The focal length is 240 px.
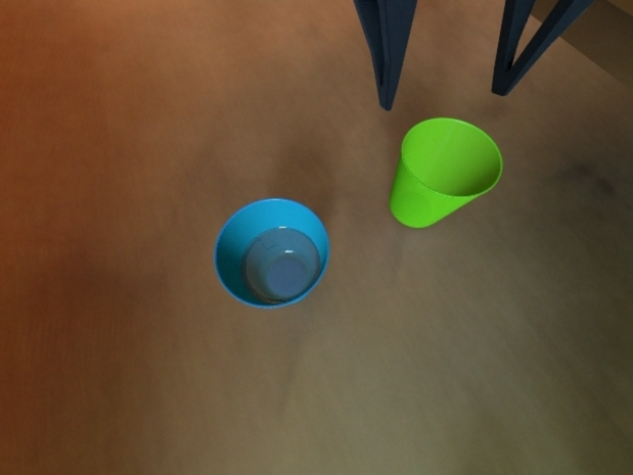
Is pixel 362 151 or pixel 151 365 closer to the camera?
pixel 151 365

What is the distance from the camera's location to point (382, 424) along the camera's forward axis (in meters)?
0.195

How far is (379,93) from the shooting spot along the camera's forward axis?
17.5cm

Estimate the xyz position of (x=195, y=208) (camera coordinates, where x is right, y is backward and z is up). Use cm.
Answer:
(-13.4, -27.0, 3.1)

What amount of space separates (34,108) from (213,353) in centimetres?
41.5

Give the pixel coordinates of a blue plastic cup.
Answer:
(268, 253)

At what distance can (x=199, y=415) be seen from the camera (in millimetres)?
199

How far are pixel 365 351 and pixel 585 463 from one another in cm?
18.0

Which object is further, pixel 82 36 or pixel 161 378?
pixel 82 36

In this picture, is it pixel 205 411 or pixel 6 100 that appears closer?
pixel 205 411

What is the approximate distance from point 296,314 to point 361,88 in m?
0.310

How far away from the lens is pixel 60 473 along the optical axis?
186mm

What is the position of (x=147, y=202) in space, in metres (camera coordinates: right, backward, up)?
(-0.189, -0.274, 0.039)

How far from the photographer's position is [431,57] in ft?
1.176

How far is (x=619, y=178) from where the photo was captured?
0.278 metres

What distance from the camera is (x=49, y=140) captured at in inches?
12.18

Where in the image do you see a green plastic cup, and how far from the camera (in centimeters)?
(434, 183), 26.1 centimeters

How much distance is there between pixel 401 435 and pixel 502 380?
9.9 cm

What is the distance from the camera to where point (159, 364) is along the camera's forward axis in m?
0.213
